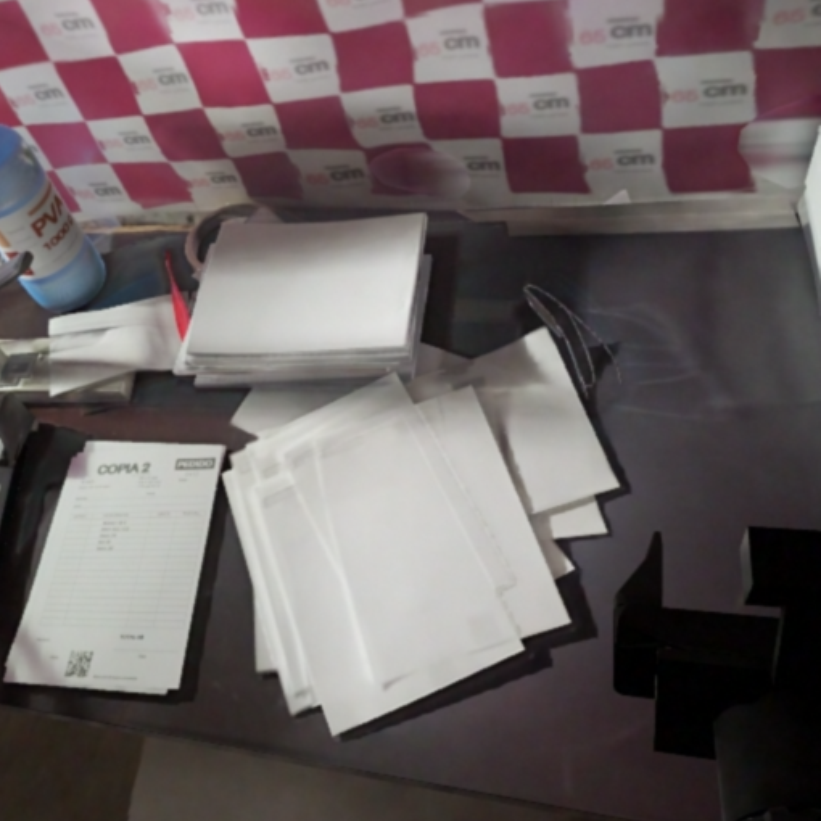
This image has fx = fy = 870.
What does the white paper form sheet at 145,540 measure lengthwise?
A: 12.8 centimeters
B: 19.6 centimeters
B: 19.6 centimeters
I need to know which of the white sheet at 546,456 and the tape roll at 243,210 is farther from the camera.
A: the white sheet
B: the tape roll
B: the tape roll
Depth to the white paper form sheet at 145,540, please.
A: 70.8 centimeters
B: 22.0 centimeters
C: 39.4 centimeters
A: 70.8 centimeters
